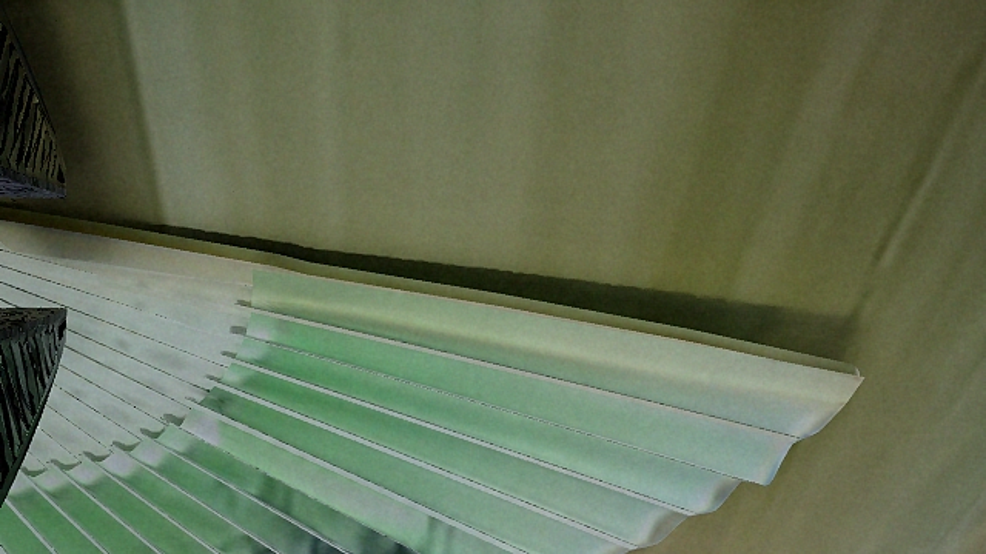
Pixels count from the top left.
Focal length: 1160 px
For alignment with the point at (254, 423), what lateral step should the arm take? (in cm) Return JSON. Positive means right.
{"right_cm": 2.3}
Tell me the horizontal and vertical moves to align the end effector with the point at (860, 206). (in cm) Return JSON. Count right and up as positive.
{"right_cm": 13.7, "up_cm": 0.8}
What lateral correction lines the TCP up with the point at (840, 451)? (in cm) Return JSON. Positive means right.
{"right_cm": 14.5}
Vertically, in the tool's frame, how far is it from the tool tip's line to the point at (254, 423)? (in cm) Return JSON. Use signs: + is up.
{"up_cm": -3.6}
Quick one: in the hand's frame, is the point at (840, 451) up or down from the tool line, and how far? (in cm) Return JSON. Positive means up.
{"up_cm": -4.2}
